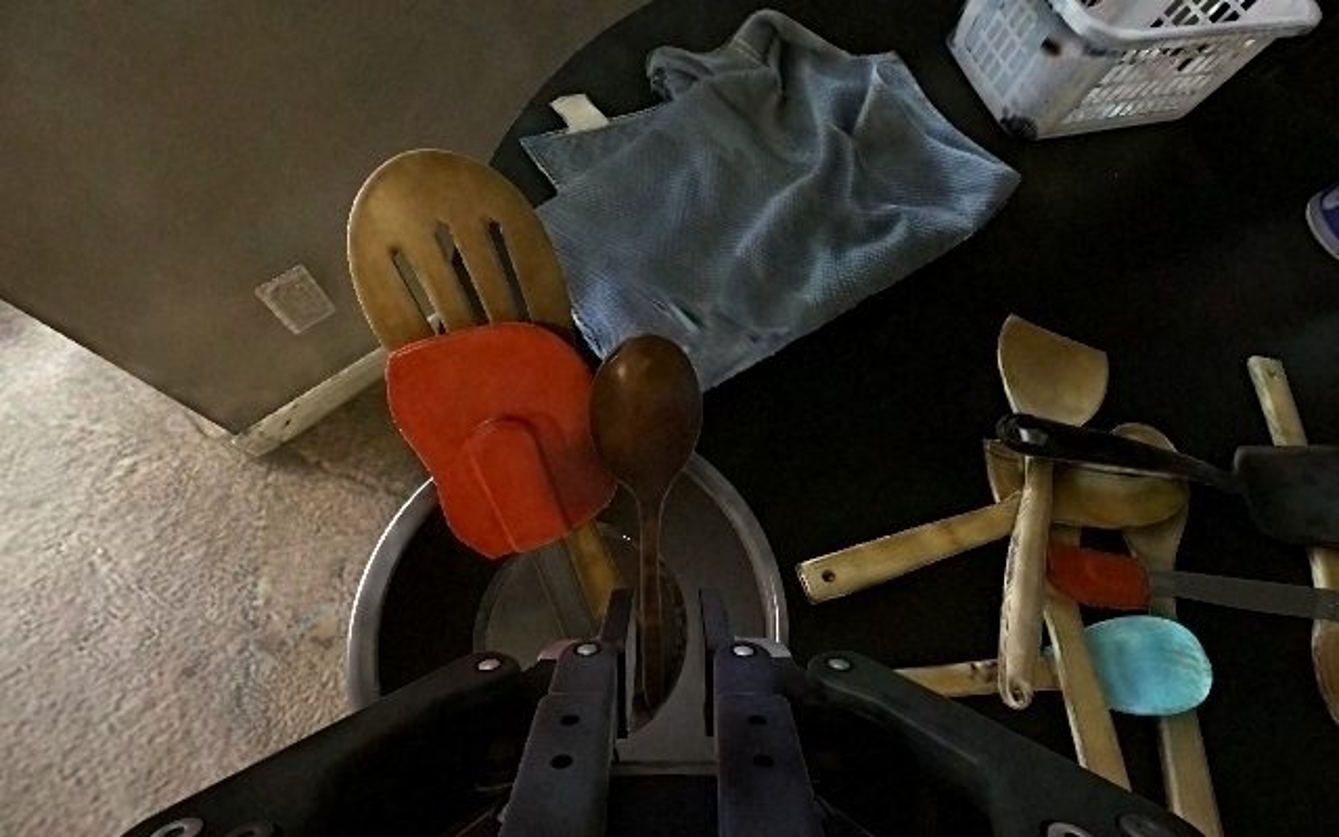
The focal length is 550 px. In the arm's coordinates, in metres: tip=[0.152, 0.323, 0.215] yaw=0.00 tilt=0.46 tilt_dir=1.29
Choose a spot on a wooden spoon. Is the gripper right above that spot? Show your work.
Wooden spoon: pixel (662, 432)
Spot straight below the gripper: (632, 631)
Offset right in the picture ≈ 0.000 m
Offset up in the picture ≈ 0.062 m
Picture right, in the arm's axes = (cos(yaw), sin(yaw)) = (cos(0.00), sin(0.00)) = (1.000, 0.000)
Picture up, in the arm's axes = (-sin(yaw), cos(yaw)) = (0.000, 1.000)
Move = offset right × picture right + offset up × picture up = 0.000 × (1.000, 0.000) + 0.062 × (0.000, 1.000) = (0.000, 0.062) m
Goal = tip + move = (0.152, 0.323) + (0.000, 0.062) = (0.152, 0.385) m
Distance to move = √(0.000² + 0.062²) = 0.062 m
Lined up (within 0.02 m)? 0.062 ≥ 0.02, so no
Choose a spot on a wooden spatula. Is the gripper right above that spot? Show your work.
Wooden spatula: pixel (1015, 607)
Spot straight below the gripper: (632, 631)
Offset right in the picture ≈ 0.232 m
Offset up in the picture ≈ 0.013 m
Picture right, in the arm's axes = (cos(yaw), sin(yaw)) = (cos(0.00), sin(0.00)) = (1.000, 0.000)
Picture up, in the arm's axes = (-sin(yaw), cos(yaw)) = (0.000, 1.000)
Move = offset right × picture right + offset up × picture up = 0.232 × (1.000, 0.000) + 0.013 × (0.000, 1.000) = (0.232, 0.013) m
Goal = tip + move = (0.152, 0.323) + (0.232, 0.013) = (0.384, 0.336) m
Distance to move = √(0.232² + 0.013²) = 0.232 m
Lined up (within 0.02 m)? 0.232 ≥ 0.02, so no
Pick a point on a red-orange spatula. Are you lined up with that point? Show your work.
Red-orange spatula: pixel (482, 444)
Spot straight below the gripper: (632, 631)
Offset right in the picture ≈ -0.059 m
Offset up in the picture ≈ 0.055 m
Picture right, in the arm's axes = (cos(yaw), sin(yaw)) = (cos(0.00), sin(0.00)) = (1.000, 0.000)
Picture up, in the arm's axes = (-sin(yaw), cos(yaw)) = (0.000, 1.000)
Move = offset right × picture right + offset up × picture up = -0.059 × (1.000, 0.000) + 0.055 × (0.000, 1.000) = (-0.059, 0.055) m
Goal = tip + move = (0.152, 0.323) + (-0.059, 0.055) = (0.093, 0.378) m
Distance to move = √((-0.059)² + 0.055²) = 0.081 m
Lined up (within 0.02 m)? 0.081 ≥ 0.02, so no
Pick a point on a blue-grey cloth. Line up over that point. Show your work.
Blue-grey cloth: pixel (743, 157)
Spot straight below the gripper: (632, 631)
Offset right in the picture ≈ 0.090 m
Offset up in the picture ≈ 0.377 m
Picture right, in the arm's axes = (cos(yaw), sin(yaw)) = (cos(0.00), sin(0.00)) = (1.000, 0.000)
Picture up, in the arm's axes = (-sin(yaw), cos(yaw)) = (0.000, 1.000)
Move = offset right × picture right + offset up × picture up = 0.090 × (1.000, 0.000) + 0.377 × (0.000, 1.000) = (0.090, 0.377) m
Goal = tip + move = (0.152, 0.323) + (0.090, 0.377) = (0.242, 0.700) m
Distance to move = √(0.090² + 0.377²) = 0.388 m
Lined up to begin with (within 0.02 m)? 0.388 ≥ 0.02, so no
